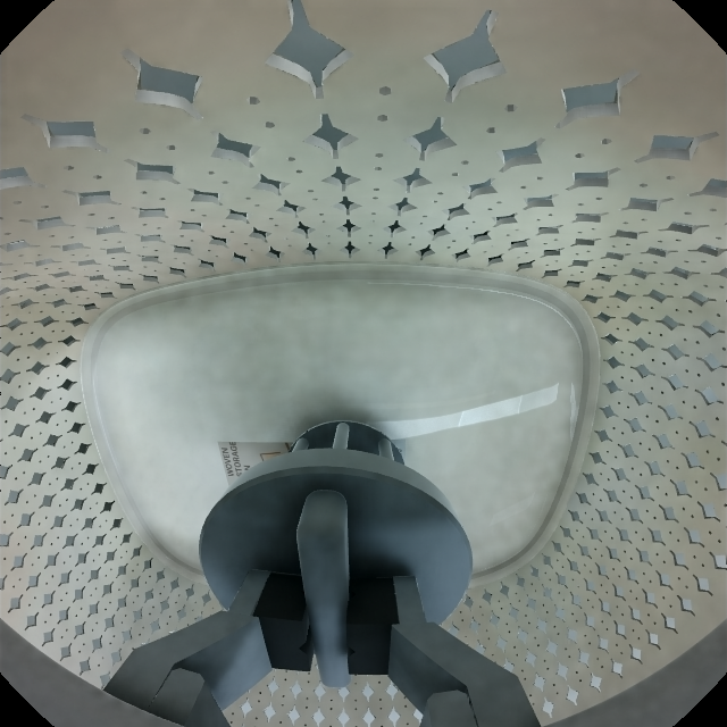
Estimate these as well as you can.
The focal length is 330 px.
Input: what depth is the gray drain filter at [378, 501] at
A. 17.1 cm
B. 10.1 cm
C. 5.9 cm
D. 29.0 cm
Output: C
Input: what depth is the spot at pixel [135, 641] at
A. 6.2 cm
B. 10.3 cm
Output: B
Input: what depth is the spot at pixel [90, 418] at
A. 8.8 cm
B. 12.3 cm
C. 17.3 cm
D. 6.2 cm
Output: B
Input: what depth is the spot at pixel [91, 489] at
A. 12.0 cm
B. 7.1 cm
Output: A
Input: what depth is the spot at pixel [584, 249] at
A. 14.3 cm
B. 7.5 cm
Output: B
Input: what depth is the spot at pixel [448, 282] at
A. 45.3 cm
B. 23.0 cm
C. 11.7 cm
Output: C
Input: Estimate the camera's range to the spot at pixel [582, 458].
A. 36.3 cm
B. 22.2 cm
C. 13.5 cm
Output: C
